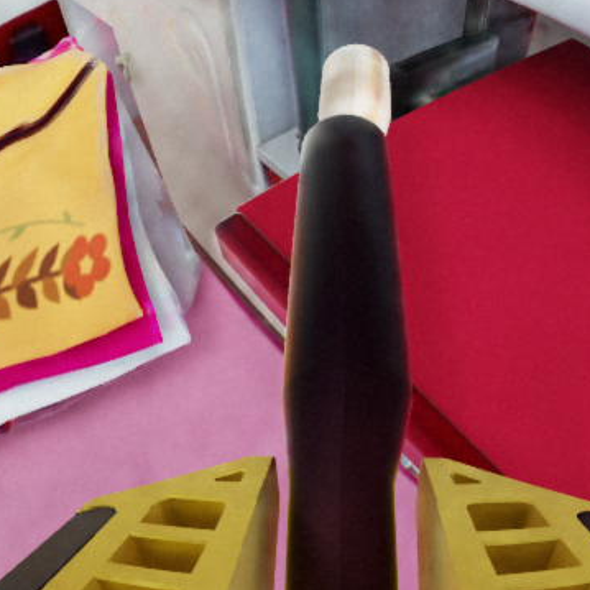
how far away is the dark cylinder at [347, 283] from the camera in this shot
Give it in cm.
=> About 9.5 cm.
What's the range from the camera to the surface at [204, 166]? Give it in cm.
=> About 71.7 cm.
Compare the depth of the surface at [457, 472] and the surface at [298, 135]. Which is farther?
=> The surface at [298, 135].
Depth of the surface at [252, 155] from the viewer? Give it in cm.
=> About 56.4 cm.
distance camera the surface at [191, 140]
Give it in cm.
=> About 69.9 cm.
